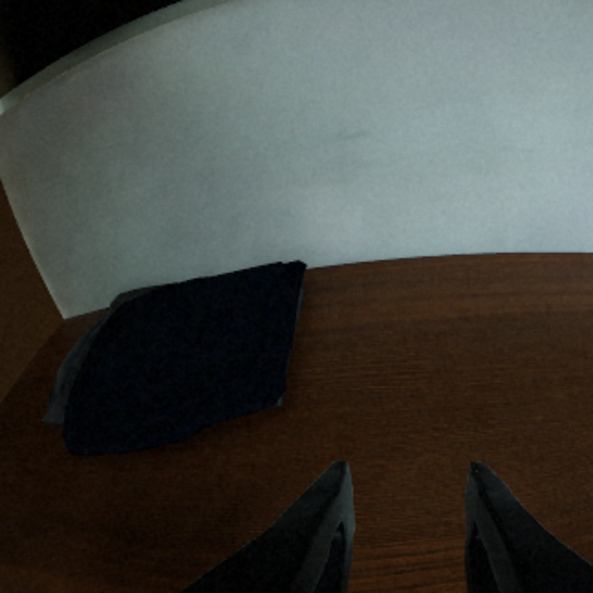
The dark blue folded cloth at (204, 339) and point (198, 573) are 24.4 centimeters apart.
Measured from the camera, the farther of the grey folded cloth at (79, 354) and the dark blue folded cloth at (204, 339) is the grey folded cloth.
The distance from the camera to point (149, 216) is 55.2 centimeters.
The 3D distance between point (339, 348) and the grey folded cloth at (79, 354) comes to 34.0 centimeters.
From the lens, point (198, 573) is about 22.3 centimeters away.
In camera coordinates, point (449, 420) has a depth of 28.4 centimeters.
